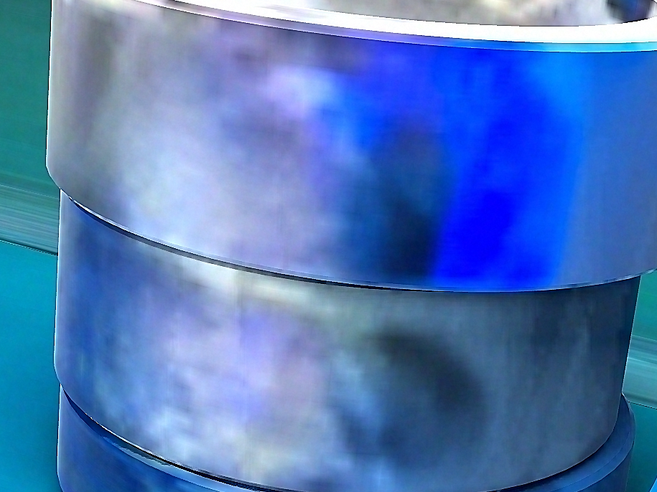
Question: Compute the depth of the spot at [185, 52] in camera coordinates.
Answer: 20.5 cm

Question: Compute the depth of the spot at [268, 9] in camera coordinates.
Answer: 20.5 cm

Question: Compute the depth of the spot at [471, 457] in camera coordinates.
Answer: 22.2 cm

Question: Compute the depth of the spot at [474, 123] in camera coordinates.
Answer: 20.0 cm

Question: Compute the depth of the spot at [273, 178] in camera coordinates.
Answer: 20.4 cm

